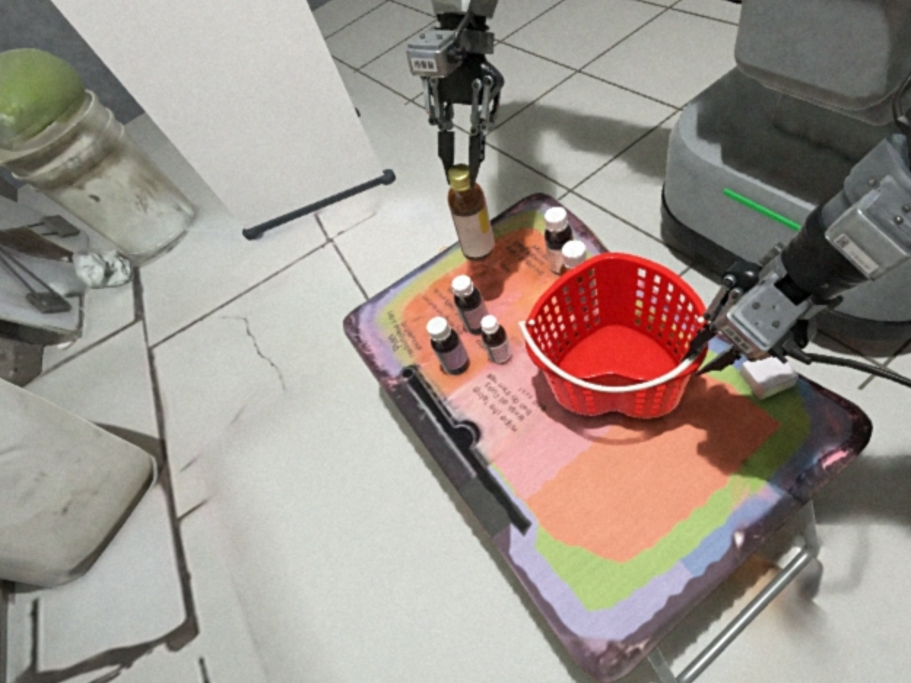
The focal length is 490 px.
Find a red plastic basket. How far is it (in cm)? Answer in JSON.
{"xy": [586, 377], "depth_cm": 53.4}
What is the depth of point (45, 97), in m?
1.234
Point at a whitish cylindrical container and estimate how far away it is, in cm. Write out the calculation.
Location: (127, 205)
Edges: (64, 210), (138, 144)
Size in the image = sqrt((138 - 64)^2 + (210 - 144)^2) = 99 px
True size ≈ 28.1 cm
Depth = focal length * true size / size in the image = 490 * 28.1 / 99 = 139.1 cm
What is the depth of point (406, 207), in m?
1.395
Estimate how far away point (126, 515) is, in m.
1.065
